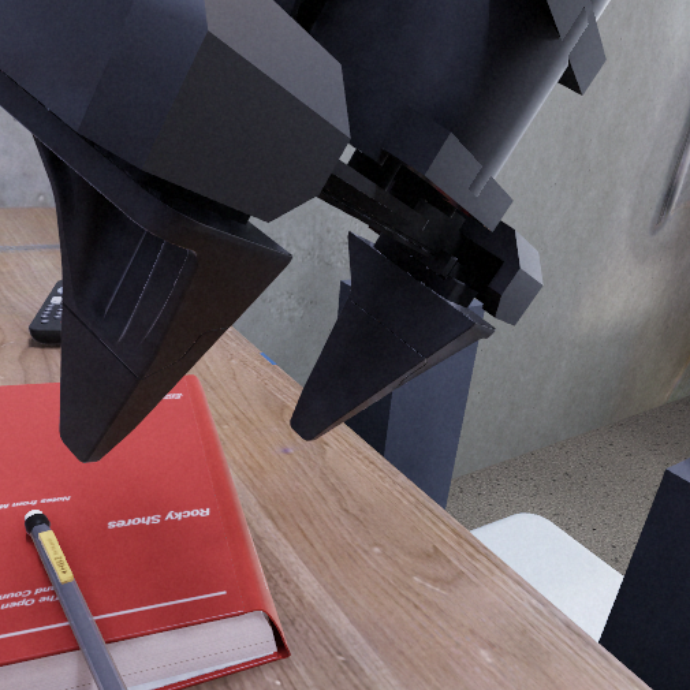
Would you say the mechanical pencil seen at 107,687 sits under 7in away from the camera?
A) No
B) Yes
A)
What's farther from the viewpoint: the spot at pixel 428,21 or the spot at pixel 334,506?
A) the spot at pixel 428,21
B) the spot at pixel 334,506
B)
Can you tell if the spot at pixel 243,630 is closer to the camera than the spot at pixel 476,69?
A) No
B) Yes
A)
